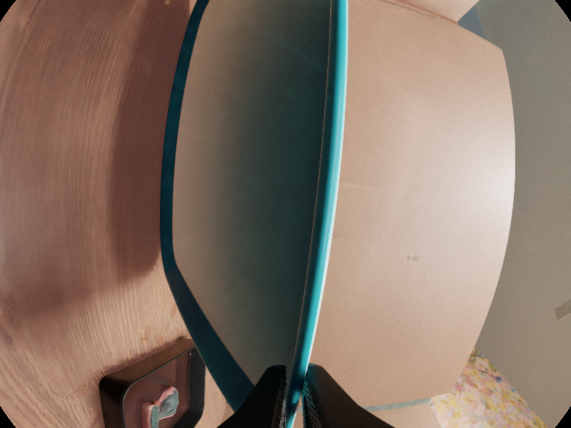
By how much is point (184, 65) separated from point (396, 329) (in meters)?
0.82

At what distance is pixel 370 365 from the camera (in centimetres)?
63.5

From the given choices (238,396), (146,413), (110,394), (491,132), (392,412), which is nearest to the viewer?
(238,396)

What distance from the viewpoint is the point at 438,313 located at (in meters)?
0.61

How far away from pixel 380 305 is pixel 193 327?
58.4 cm

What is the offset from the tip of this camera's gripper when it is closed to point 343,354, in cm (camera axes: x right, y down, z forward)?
(17.6, 37.9, 56.3)

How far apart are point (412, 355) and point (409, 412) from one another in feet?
1.15

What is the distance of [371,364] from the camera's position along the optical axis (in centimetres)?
63.5

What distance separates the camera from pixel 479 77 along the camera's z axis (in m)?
0.51

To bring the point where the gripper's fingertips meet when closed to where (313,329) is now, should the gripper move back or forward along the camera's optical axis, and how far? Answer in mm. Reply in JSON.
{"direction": "back", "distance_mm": 16}

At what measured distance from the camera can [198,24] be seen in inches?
9.91

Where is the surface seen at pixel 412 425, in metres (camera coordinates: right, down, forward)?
(0.496, 0.828, 0.567)

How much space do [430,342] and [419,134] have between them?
0.67 m

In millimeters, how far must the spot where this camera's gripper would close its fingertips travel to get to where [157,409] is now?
308

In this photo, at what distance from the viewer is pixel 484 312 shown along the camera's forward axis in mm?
598

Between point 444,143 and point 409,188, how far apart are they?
18.3 cm

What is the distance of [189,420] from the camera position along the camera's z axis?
30.0 centimetres

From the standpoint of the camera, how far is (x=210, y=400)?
1.691ft

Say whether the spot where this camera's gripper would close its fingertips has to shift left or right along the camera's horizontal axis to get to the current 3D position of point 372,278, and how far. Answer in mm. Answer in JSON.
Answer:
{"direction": "right", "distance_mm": 237}

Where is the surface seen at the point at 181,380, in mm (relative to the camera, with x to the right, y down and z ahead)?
(-190, 305, 332)

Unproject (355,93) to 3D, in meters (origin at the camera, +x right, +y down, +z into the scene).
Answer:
(0.184, -0.320, 0.554)

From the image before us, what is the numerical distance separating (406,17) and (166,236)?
886 mm

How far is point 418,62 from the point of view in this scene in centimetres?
52.5

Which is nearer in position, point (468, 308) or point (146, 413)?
point (146, 413)

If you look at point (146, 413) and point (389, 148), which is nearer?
point (146, 413)

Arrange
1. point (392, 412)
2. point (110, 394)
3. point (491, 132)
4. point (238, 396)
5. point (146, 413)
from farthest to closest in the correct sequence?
point (392, 412), point (491, 132), point (146, 413), point (110, 394), point (238, 396)

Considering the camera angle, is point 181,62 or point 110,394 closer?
point 110,394
